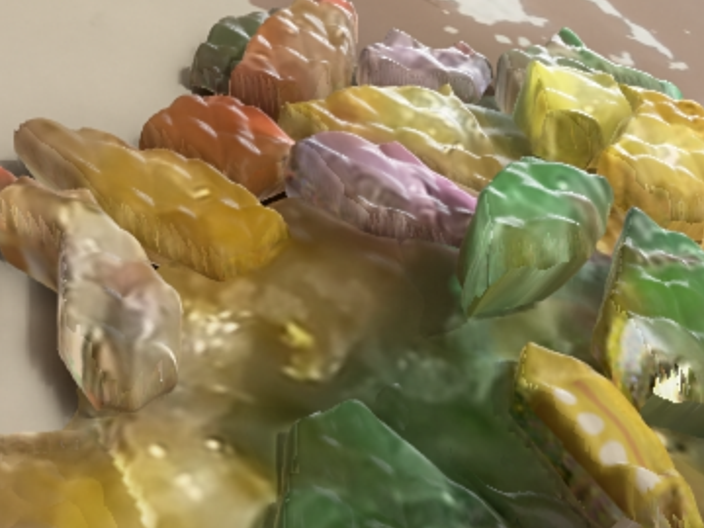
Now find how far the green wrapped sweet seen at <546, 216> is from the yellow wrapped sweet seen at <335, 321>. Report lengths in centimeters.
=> 3.0
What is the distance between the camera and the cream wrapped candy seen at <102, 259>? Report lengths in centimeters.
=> 12.1
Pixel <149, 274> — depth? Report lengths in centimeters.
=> 12.2
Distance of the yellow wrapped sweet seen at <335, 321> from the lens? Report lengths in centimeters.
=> 13.2
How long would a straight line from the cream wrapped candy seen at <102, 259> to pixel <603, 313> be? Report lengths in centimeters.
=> 6.5
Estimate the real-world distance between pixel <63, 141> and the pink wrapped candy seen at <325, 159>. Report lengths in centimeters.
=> 3.8
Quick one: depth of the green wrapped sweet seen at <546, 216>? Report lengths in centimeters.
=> 13.1
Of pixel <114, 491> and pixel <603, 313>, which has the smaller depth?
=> pixel <114, 491>
